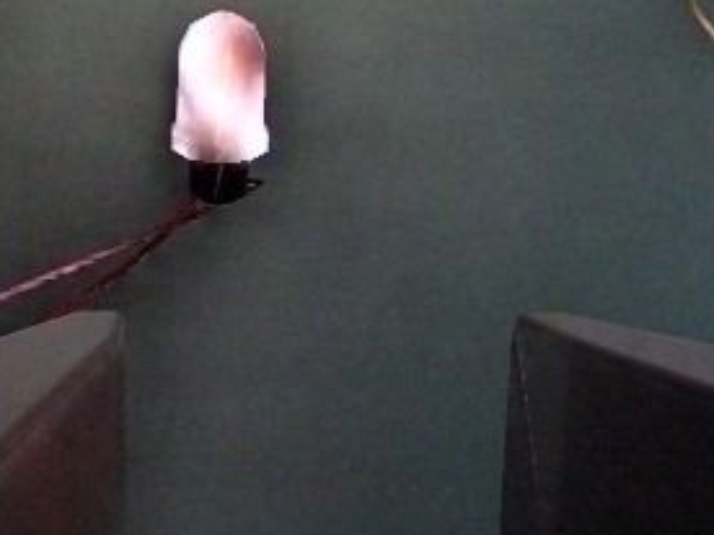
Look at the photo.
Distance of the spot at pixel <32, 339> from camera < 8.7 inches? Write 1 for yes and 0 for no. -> 1
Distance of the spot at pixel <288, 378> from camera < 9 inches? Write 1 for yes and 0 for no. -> 1
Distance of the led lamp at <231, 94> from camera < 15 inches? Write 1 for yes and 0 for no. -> 1
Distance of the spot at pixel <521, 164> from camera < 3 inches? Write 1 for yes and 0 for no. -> 0
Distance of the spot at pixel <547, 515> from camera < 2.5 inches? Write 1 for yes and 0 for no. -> 0
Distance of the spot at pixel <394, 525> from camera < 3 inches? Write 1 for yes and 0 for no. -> 0
